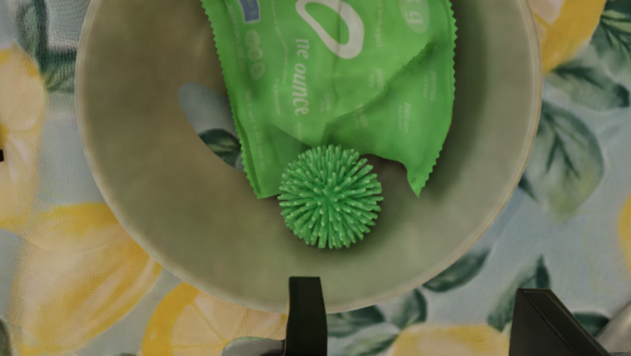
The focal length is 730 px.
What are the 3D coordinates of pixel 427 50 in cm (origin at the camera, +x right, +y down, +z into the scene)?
(3.9, -4.5, 25.7)

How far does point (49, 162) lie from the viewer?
0.281 metres

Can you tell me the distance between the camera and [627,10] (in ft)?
0.955

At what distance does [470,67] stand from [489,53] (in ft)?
0.042

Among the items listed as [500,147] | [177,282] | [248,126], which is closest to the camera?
[500,147]

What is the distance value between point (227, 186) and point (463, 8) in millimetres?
109

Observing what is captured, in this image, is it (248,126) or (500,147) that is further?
(248,126)

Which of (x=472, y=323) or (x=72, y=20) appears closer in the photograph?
(x=72, y=20)

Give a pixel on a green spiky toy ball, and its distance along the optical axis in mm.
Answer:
[316,212], 254 mm

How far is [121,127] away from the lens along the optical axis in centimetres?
24.6

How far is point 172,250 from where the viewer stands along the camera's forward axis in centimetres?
24.3

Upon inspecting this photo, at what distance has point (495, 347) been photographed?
328mm

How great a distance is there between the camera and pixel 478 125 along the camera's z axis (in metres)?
0.260

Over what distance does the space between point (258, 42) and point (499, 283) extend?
149mm

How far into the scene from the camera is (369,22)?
25.1 centimetres

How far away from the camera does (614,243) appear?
0.318m

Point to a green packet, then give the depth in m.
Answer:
[388, 78], 0.256 m

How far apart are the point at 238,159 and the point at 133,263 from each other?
0.213ft

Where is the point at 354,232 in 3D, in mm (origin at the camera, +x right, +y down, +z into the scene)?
(14, 20, 266)

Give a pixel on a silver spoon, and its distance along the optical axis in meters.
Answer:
(627,334), 0.325 meters
